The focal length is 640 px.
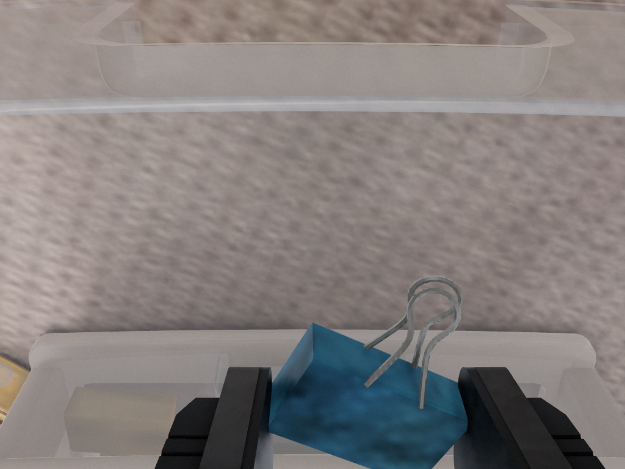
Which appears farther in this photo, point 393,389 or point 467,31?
point 467,31

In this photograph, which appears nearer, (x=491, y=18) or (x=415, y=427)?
(x=415, y=427)

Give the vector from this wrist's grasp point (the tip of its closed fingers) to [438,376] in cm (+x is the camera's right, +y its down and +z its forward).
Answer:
(1.2, -0.9, 0.4)

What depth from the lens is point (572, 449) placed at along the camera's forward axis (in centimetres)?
8.7

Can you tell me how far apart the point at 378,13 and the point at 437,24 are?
0.69 inches

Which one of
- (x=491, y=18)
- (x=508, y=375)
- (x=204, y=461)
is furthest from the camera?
(x=491, y=18)

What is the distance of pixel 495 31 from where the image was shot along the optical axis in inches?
7.27

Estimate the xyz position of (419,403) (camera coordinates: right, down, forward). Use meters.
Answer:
(0.016, 0.026, 0.098)

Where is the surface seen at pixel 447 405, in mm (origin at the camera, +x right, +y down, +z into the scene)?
(21, 27, 101)

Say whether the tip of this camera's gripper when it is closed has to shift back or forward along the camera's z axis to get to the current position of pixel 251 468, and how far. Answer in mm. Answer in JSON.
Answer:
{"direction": "back", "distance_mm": 25}

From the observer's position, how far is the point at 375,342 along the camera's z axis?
0.334 ft

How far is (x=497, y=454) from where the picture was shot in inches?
3.33

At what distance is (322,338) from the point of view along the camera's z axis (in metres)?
0.10

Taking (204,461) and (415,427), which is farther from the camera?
(415,427)

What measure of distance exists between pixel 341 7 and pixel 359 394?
0.12 metres

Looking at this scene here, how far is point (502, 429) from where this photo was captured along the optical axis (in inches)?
3.33

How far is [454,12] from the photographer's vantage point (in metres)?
0.18

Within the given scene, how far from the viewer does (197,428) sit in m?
0.09

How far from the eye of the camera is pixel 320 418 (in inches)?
3.91

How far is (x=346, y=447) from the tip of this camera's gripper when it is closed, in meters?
0.004

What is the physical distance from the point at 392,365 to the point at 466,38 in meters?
0.12

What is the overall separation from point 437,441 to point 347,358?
0.069 feet

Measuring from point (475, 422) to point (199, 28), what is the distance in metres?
0.14

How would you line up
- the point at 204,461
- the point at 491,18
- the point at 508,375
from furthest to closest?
the point at 491,18, the point at 508,375, the point at 204,461

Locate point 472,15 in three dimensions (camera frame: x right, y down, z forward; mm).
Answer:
(46, -63, 183)

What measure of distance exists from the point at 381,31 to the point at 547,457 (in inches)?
5.40

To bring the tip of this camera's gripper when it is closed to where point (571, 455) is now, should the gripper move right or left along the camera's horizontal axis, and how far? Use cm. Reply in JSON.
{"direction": "right", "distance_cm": 2.6}
